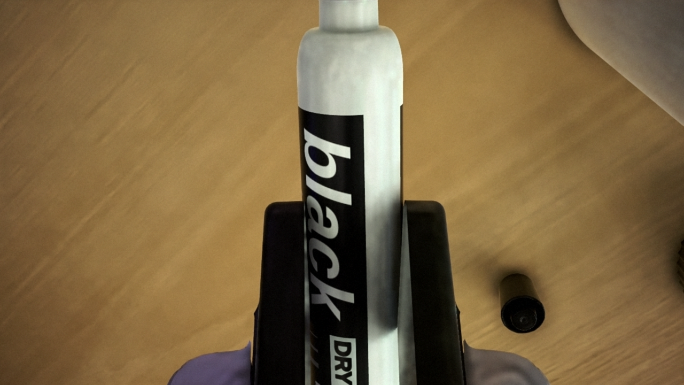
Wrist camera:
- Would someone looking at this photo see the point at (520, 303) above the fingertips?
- No.
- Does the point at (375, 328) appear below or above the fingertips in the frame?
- Below.
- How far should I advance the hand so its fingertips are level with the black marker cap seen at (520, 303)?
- 9.5 cm.
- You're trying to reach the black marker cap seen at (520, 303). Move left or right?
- Right.
